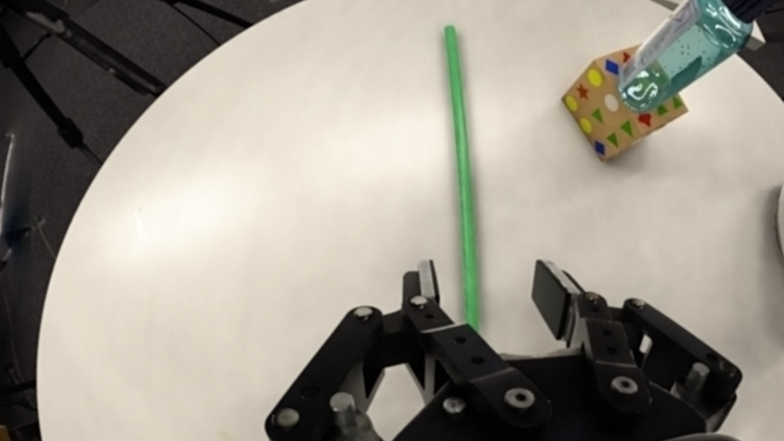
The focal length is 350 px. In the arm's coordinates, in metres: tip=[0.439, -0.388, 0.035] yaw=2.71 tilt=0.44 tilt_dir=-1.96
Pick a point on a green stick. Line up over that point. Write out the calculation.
Green stick: pixel (468, 227)
Going straight down, the gripper lands at: (470, 278)
Error right in the picture ≈ -0.001 m
Error up in the picture ≈ 0.030 m
Picture right, in the arm's axes = (cos(yaw), sin(yaw)) = (cos(2.71), sin(2.71)) = (-0.908, 0.418)
Picture up, in the arm's axes = (-sin(yaw), cos(yaw)) = (-0.418, -0.908)
Move = error right × picture right + error up × picture up = -0.001 × (-0.908, 0.418) + 0.030 × (-0.418, -0.908) = (-0.012, -0.028) m
New position = tip + move = (0.439, -0.388) + (-0.012, -0.028) = (0.427, -0.416) m
Distance to move = √((-0.012)² + (-0.028)²) = 0.030 m
Lined up before moving (within 0.02 m)? 0.030 ≥ 0.02, so no
